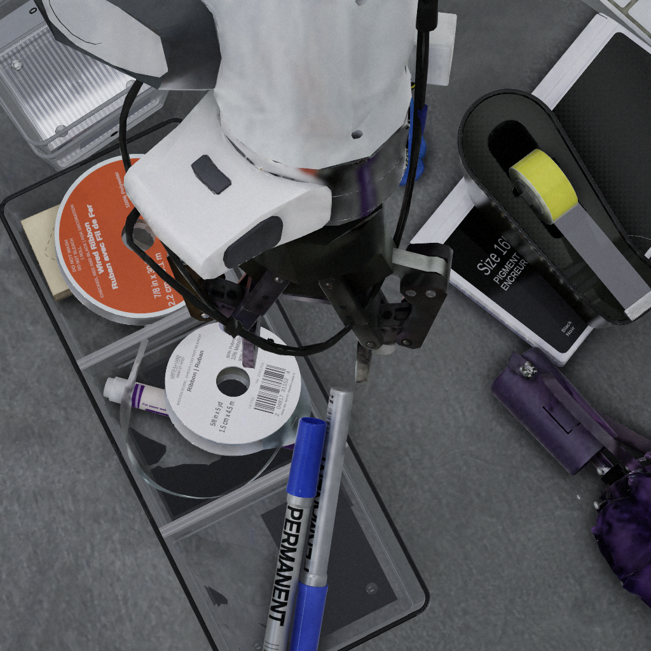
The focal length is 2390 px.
How far back from the lens is the silver marker @ <327, 496>? No need to be exact. 1.4m.
I'd like the distance from the camera to the black tape dispenser @ <603, 299>. No need to be exact. 1.4m.
What distance is the tape roll @ <547, 177> from the camera at? No need to be exact. 1.4m.
How much more distant from the viewpoint is the spot at <95, 259> than the spot at <370, 354>? No need to be exact. 0.2m.
I'm trying to tell which is farther from the camera, the spot at <191, 396> or the spot at <316, 203>. The spot at <191, 396>.
